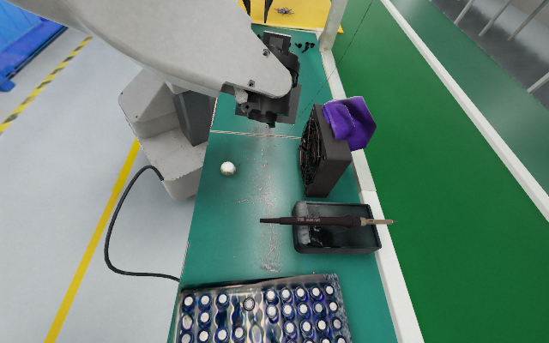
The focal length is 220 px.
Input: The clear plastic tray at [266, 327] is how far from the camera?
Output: About 27.6 cm.
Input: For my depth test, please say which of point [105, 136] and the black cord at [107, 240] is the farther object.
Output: I think point [105, 136].
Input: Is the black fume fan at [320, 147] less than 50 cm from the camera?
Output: Yes
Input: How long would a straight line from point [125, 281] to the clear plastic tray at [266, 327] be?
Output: roughly 92.4 cm
